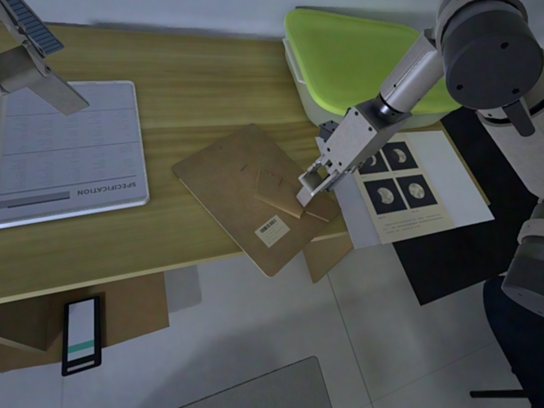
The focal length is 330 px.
Q: Judging from the image, how far is the phone at (80, 348) from the brown backing board at (270, 187) (cm)?
A: 71.4
Q: the camera and the brown backing board at (270, 187) less than 100 cm apart? Reply YES or NO.
A: YES
Q: What is the distance between the point at (1, 2) and the picture sheet at (392, 194), measured point to point (cm)?
A: 50.7
Q: Find the distance between the phone at (80, 348) and the camera. Measure in cm.
A: 91.5
Q: Would the picture sheet at (392, 194) be more than 30 cm from the camera in this shot? Reply YES or NO.
A: YES
Q: Which is farther out, the point at (22, 135) or the point at (40, 83)?
A: point at (22, 135)
Q: Say which is more distant from the camera: the point at (90, 313) or the point at (1, 2).
A: point at (90, 313)
